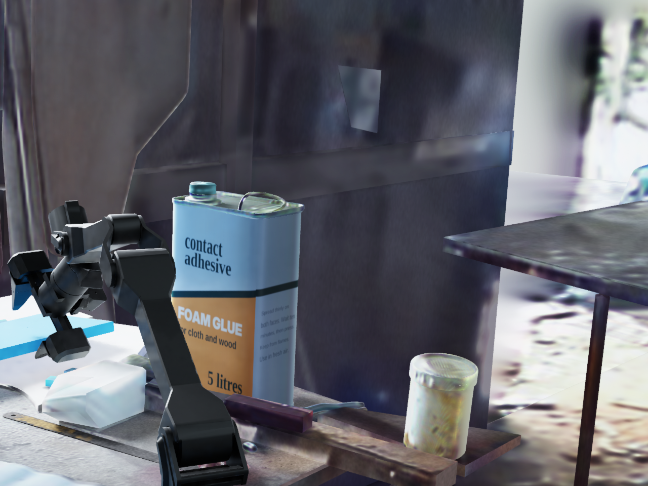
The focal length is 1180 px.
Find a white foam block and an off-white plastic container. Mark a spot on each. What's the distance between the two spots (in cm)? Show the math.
White foam block: at (94, 385), depth: about 164.7 cm
Off-white plastic container: at (450, 418), depth: about 153.5 cm
Difference across the image: about 48.4 cm
Depth difference = 164.7 - 153.5 = 11.2 cm
Straight-line distance = sqrt(difference across the image^2 + depth difference^2) = sqrt(48.4^2 + 11.2^2) = 49.7 cm
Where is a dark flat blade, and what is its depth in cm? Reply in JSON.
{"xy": [116, 446], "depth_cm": 158.4}
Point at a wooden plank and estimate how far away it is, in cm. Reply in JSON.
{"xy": [390, 463], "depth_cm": 151.2}
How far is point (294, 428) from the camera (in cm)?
159.5
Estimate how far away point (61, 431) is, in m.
1.626
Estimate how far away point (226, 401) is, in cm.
163.8
